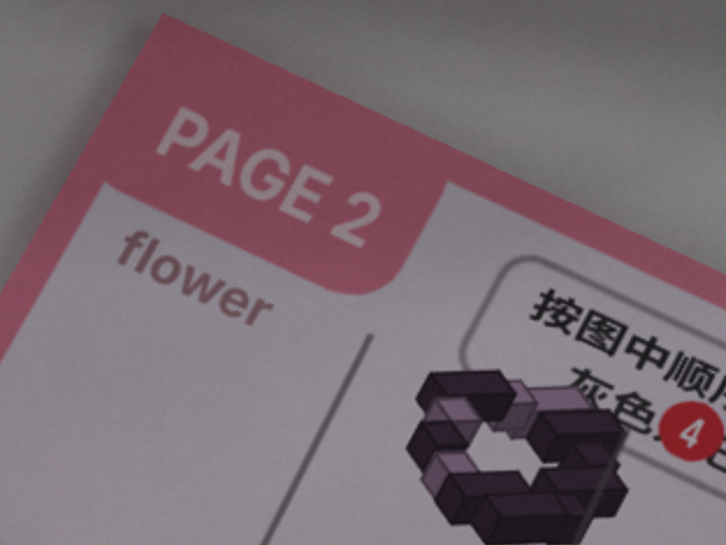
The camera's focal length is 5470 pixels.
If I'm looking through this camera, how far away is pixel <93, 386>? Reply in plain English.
The depth is 52.3 cm.
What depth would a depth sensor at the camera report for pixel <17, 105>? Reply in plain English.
Pixel <17, 105> sits about 53.8 cm away.
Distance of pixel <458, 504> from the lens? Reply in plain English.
I'd estimate 51.9 cm.
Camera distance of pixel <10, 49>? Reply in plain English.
That's 54.0 cm.
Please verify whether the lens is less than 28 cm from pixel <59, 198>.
no
